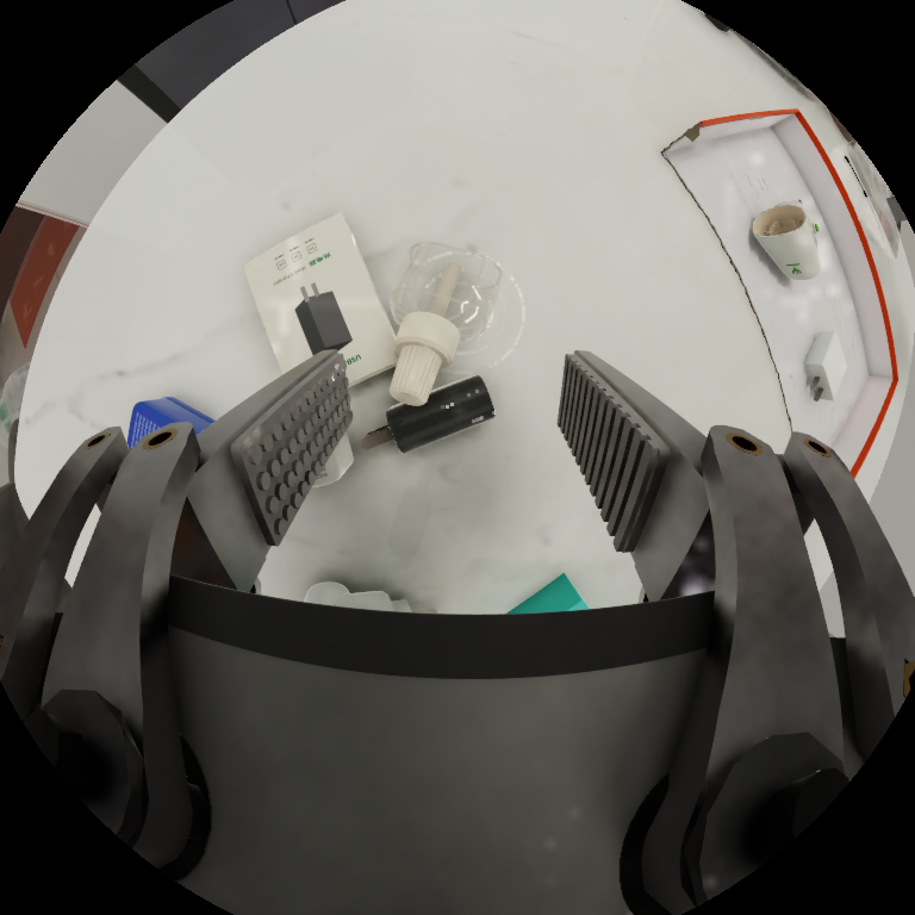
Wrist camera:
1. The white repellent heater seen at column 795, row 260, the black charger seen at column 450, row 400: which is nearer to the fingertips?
The black charger.
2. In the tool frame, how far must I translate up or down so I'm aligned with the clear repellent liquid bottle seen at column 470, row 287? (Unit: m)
Up: 0.024 m.
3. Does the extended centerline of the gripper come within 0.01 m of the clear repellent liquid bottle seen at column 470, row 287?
Nope.
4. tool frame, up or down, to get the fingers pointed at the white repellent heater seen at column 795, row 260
Up.
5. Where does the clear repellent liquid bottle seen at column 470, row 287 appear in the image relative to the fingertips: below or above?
Above.
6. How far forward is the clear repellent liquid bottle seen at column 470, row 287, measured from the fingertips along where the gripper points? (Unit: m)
About 0.052 m.
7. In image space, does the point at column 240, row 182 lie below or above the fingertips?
Above.
